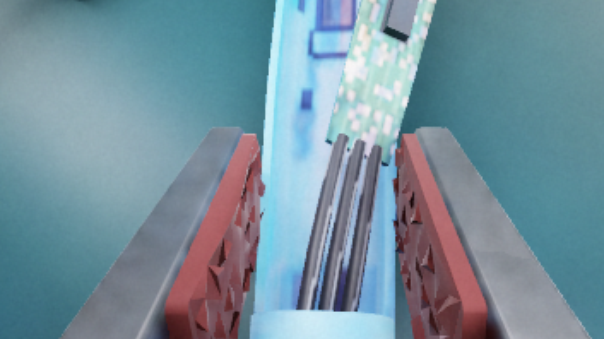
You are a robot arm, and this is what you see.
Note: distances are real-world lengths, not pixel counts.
The distance of the spot at (47, 226) from the spot at (235, 19) is about 78mm.
The camera sees the spot at (346, 95) at a depth of 76mm.
The camera sees the spot at (384, 208) at a depth of 76mm.
